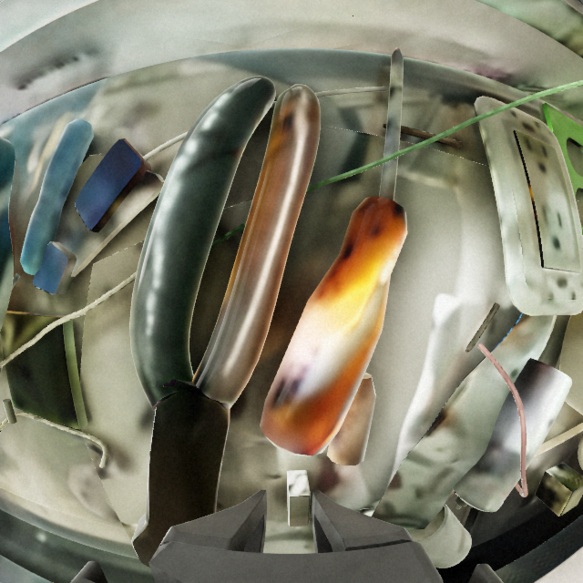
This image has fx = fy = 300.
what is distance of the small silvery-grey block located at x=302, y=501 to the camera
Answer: Roughly 0.111 metres.
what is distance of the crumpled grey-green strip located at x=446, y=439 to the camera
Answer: Roughly 0.114 metres.
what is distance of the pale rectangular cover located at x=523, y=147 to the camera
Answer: Roughly 0.101 metres.
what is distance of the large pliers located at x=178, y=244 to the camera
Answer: Roughly 0.097 metres.
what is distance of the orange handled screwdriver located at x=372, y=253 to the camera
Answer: Roughly 0.103 metres.
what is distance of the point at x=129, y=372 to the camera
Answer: Roughly 0.124 metres.
